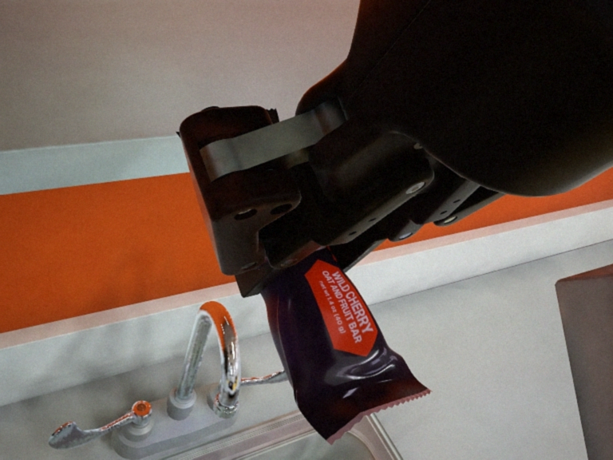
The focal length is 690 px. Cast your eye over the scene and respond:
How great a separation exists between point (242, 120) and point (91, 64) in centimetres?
24.5

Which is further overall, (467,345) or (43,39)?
(467,345)

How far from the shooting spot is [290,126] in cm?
16.7

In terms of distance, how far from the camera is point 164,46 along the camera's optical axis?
0.417 m

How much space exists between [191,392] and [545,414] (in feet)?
1.673

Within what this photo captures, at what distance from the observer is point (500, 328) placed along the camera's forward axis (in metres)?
1.064

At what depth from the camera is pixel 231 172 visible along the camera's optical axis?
0.528 ft

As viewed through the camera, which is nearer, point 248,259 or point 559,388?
point 248,259

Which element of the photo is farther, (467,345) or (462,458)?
(467,345)

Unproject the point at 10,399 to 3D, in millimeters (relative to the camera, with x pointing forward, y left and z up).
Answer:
(759, 325, -186)

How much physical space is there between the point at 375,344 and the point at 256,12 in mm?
313

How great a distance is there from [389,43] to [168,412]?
2.306 feet

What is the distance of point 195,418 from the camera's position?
788 mm

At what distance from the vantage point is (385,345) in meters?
0.255

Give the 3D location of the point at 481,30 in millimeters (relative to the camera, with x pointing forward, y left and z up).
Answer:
(124, -32, 36)

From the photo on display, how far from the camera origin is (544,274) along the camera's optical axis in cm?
119.0

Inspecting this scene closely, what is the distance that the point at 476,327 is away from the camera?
3.451ft
